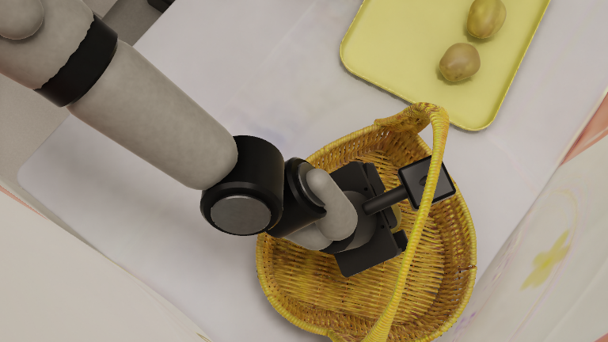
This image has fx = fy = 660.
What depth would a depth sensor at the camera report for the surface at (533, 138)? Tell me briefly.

Estimated at 83.7 cm.

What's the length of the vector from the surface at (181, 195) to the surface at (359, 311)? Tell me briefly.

25.2 cm or so.

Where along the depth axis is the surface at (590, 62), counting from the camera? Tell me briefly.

Looks like 86.7 cm.

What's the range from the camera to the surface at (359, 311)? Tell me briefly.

Maybe 76.6 cm.

